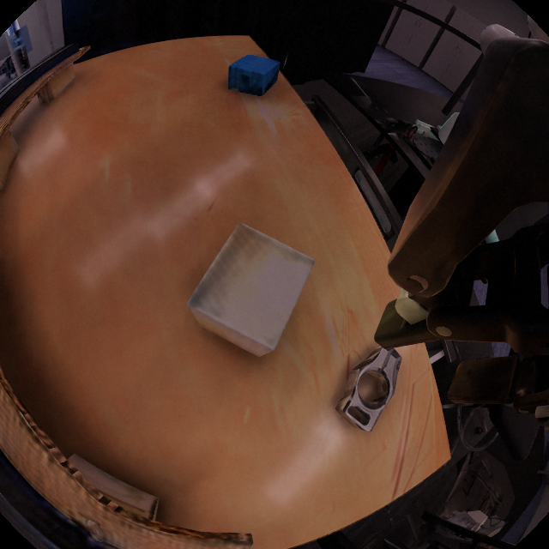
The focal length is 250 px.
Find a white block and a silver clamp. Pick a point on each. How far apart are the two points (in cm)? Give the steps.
White block: at (232, 292), depth: about 10.0 cm
Silver clamp: at (372, 364), depth: about 13.6 cm
Difference in the image plane: about 8.9 cm
Depth difference = 13.6 - 10.0 = 3.6 cm
Total distance = sqrt(difference in the image plane^2 + depth difference^2) = sqrt(8.9^2 + 3.6^2) = 9.6 cm
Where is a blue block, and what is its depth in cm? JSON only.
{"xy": [262, 75], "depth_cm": 21.3}
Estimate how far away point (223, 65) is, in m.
0.267
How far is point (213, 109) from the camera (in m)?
0.218
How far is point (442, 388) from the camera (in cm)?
104.5
